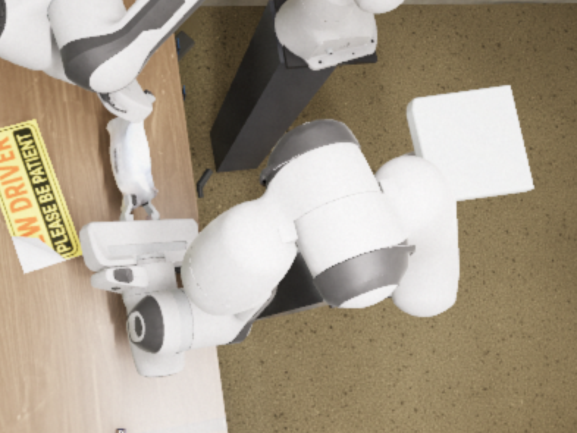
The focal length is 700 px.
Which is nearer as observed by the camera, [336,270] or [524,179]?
[336,270]

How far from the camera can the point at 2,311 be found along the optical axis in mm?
1230

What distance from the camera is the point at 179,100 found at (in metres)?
1.381

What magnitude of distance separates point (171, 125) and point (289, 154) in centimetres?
64.9

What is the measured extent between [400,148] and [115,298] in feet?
4.840

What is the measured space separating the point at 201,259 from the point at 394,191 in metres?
0.232

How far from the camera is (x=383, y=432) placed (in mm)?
2295

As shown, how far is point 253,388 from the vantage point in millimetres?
2220

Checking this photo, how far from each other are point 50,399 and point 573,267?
201.7cm

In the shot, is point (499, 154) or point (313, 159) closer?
point (313, 159)

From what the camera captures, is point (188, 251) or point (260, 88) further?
point (260, 88)

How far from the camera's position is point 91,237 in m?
1.088

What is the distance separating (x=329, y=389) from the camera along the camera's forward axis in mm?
2278

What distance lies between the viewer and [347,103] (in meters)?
2.491

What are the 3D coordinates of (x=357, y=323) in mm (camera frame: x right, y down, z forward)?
(232, 360, 2344)

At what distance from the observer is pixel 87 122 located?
1329 millimetres

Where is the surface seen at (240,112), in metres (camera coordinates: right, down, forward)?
(-0.128, -0.278, 1.869)
